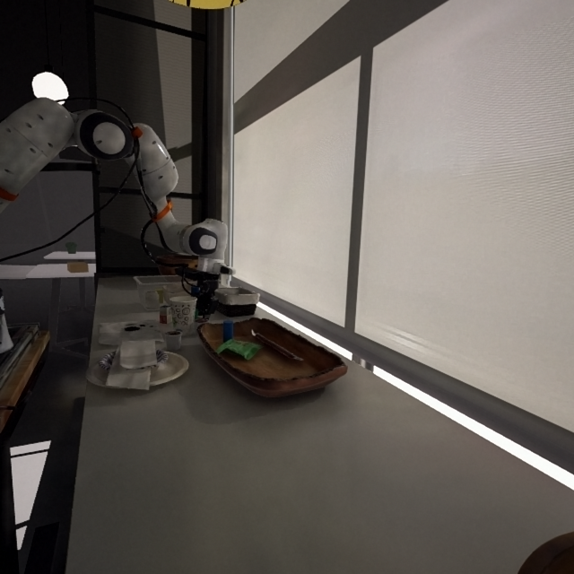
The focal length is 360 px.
From the green packet at x=244, y=350 to the spot at x=387, y=508 it is 21 in.
The estimated depth of the napkin at x=115, y=374 from the camera is 30 in.
Measured from the camera, the patterned paper cup at x=185, y=308 is 45 in away.
The camera is separated from the white paper strip at x=128, y=359 by 32 in.
From the look of it, the green packet at x=244, y=350 is 37 in from the camera.
Of the grey lined basket at x=246, y=300 and the spot at x=31, y=121, the one with the larger depth is the grey lined basket at x=246, y=300.
The range from the camera to the spot at x=387, y=508 is 19 in.
The z-distance from the camera to the spot at x=262, y=441 is 24 in.
